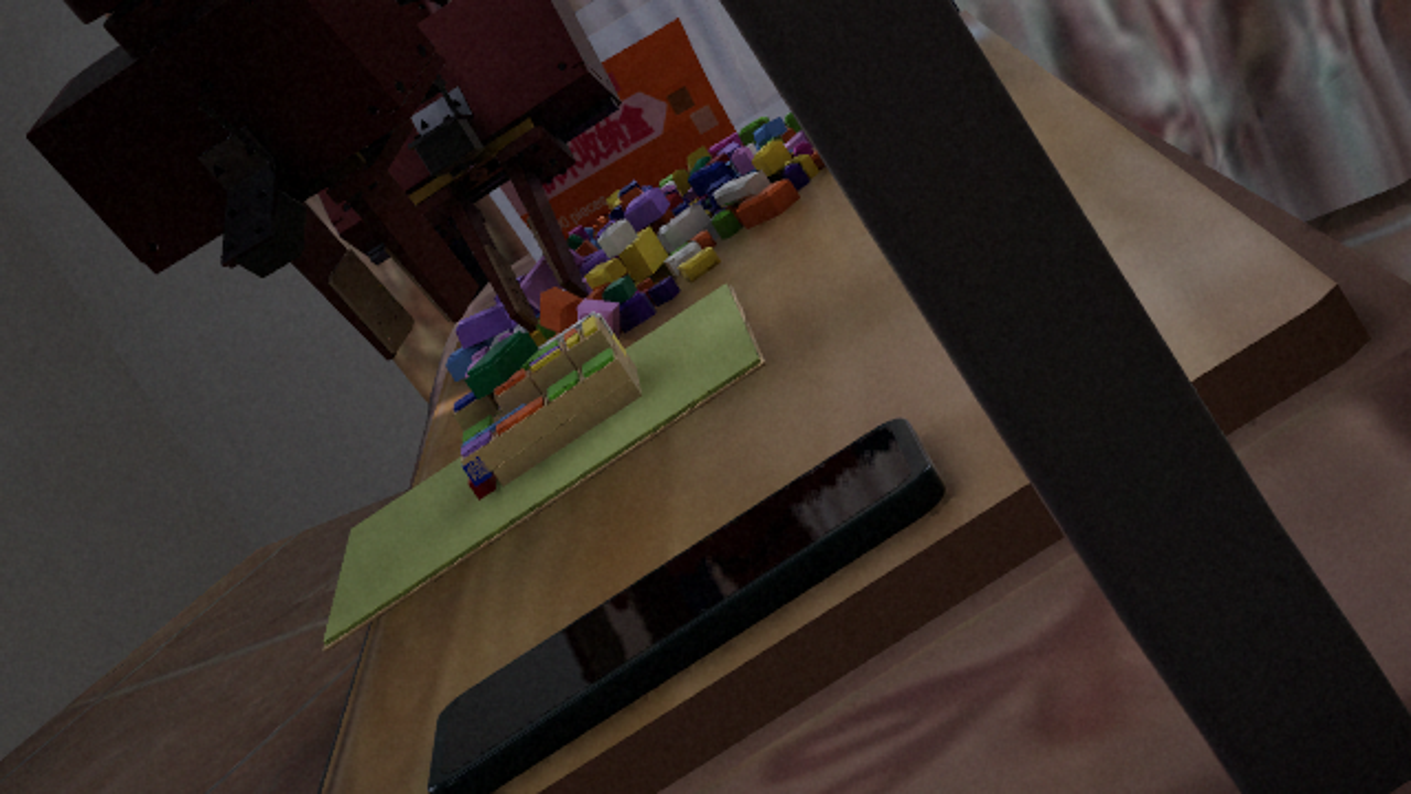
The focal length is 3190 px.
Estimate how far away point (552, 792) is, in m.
0.82
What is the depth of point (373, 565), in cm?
123.6
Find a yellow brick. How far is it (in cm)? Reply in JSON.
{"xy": [642, 265], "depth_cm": 144.3}
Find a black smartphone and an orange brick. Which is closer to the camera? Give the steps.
Black smartphone: pixel (748, 589), depth ≈ 84.3 cm
Orange brick: pixel (757, 210), depth ≈ 143.8 cm
Compare the depths: 84.3 < 143.8
Answer: black smartphone
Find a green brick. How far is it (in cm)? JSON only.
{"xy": [510, 351], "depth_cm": 125.7}
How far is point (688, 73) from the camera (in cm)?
178.2
